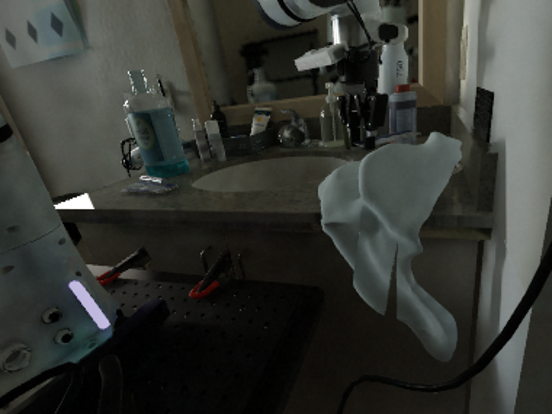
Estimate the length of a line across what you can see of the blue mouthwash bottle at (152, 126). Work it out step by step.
Actual span: about 26.9 cm
Edges: (136, 70), (168, 177)
Apparent span = sqrt((168 - 136)^2 + (177 - 70)^2) = 112 px
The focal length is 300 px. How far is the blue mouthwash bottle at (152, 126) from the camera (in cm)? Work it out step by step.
Distance = focal length * actual span / apparent span = 300 * 26.9 / 112 = 72.1 cm
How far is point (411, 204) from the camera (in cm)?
35.1
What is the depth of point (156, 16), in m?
1.027
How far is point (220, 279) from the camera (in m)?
0.534
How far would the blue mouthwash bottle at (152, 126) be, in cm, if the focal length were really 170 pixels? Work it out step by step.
Distance = focal length * actual span / apparent span = 170 * 26.9 / 112 = 40.8 cm
